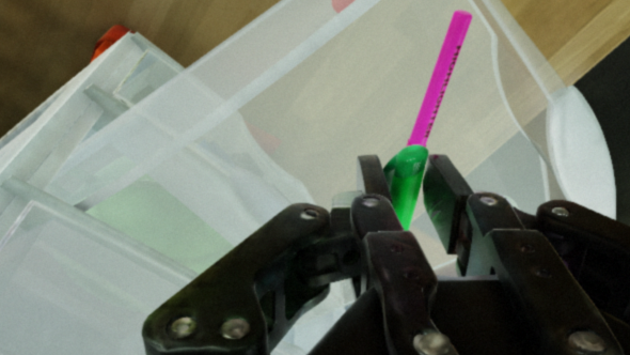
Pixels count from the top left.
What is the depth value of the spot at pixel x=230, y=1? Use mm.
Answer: 338 millimeters
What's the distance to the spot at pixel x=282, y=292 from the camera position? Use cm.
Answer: 10.7 centimeters
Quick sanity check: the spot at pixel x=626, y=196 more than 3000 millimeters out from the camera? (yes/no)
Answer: No
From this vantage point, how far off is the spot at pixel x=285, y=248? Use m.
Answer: 0.105 meters
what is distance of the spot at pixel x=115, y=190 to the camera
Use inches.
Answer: 7.2 inches
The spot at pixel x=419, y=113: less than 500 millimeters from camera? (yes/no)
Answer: Yes
